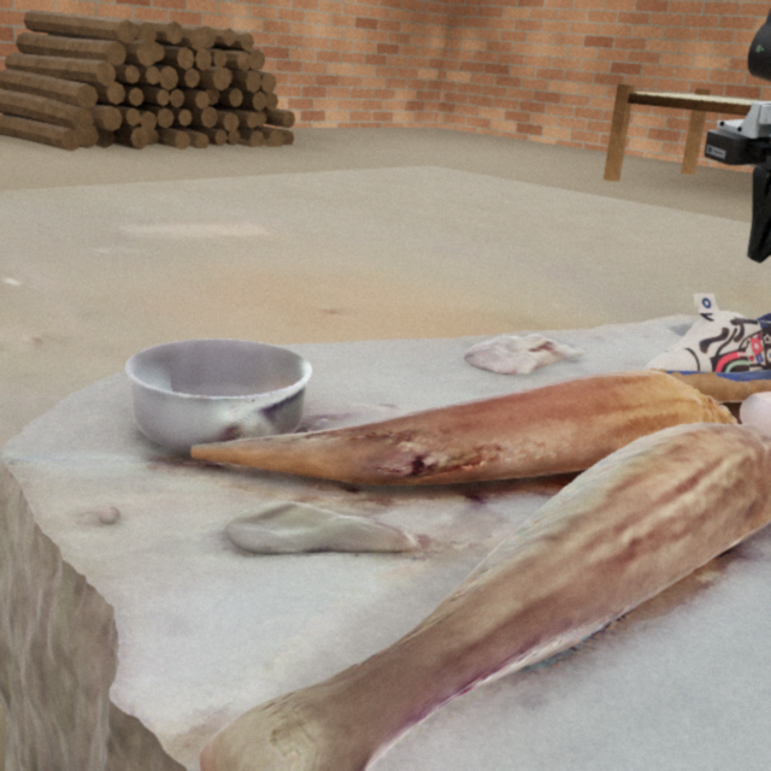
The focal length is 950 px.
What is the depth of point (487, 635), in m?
0.42
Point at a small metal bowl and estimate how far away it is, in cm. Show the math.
Pixel: (263, 401)
Opposite edges: (131, 404), (310, 375)
Apparent size = √((310 - 131)² + (404 - 375)²) = 181 px
Real size ≈ 13.2 cm
Depth = focal length × real size / apparent size = 950 × 13.2 / 181 = 69.3 cm
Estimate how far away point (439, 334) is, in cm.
206.5
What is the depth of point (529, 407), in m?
0.66
